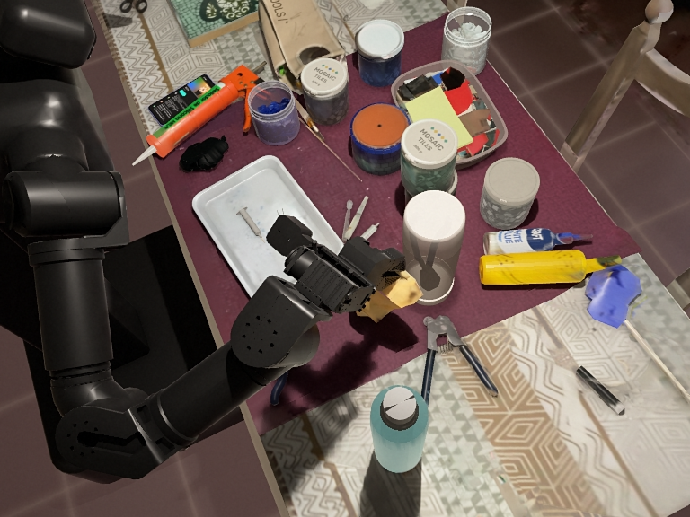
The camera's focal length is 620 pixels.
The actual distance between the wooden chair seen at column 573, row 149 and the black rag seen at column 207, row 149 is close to 3 ft.
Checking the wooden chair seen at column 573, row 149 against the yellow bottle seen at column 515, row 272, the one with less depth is the yellow bottle.
